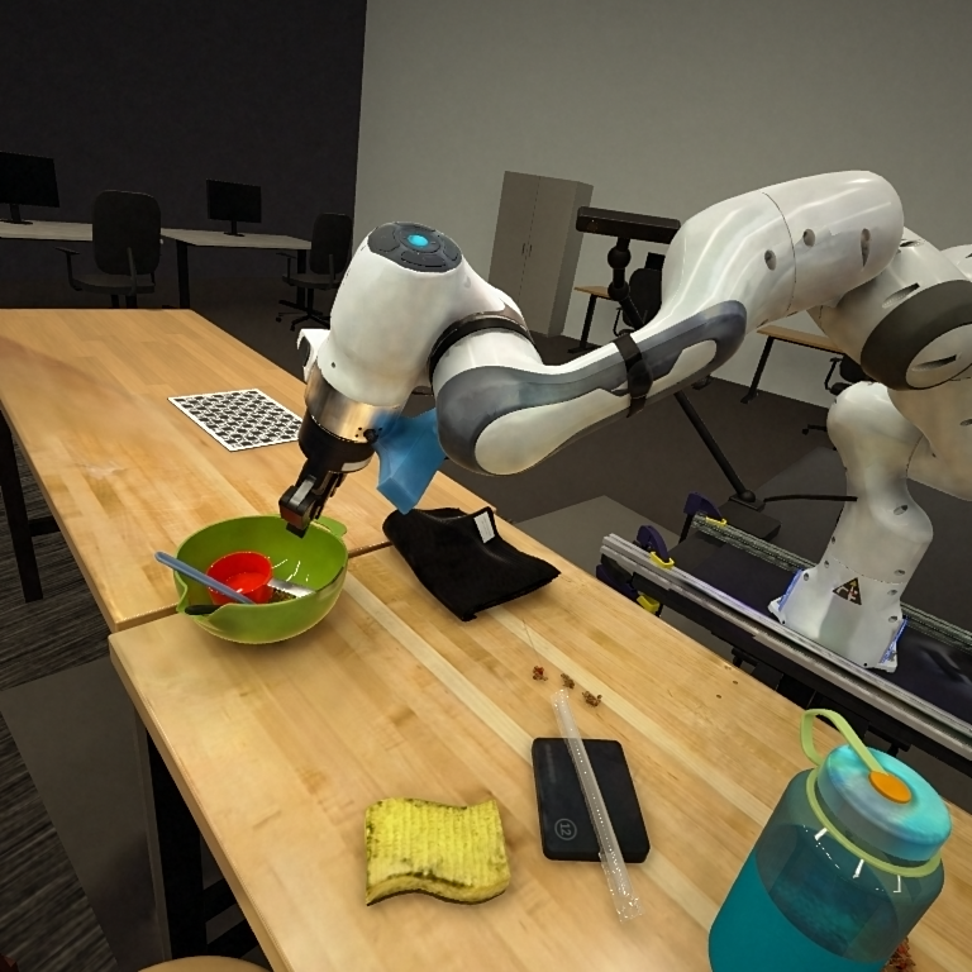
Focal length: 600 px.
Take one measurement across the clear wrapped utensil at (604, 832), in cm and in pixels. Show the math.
Real size ≈ 22.1 cm
Edge pixels: (557, 691), (633, 918)
Size in the image = √((633 − 557)² + (918 − 691)²) = 239 px
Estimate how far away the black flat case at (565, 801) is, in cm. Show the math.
Real size ≈ 11.6 cm
Edge pixels: (558, 737), (572, 860)
Size in the image = √((572 − 558)² + (860 − 737)²) = 124 px
Depth = focal length × real size / size in the image = 600 × 11.6 / 124 = 56.1 cm
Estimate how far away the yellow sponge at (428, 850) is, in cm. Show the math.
Real size ≈ 11.1 cm
Edge pixels: (365, 851), (506, 850)
Size in the image = √((506 − 365)² + (851 − 850)²) = 141 px
Depth = focal length × real size / size in the image = 600 × 11.1 / 141 = 47.2 cm
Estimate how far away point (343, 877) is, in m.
0.474
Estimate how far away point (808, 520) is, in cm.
138.0
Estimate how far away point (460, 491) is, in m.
1.116
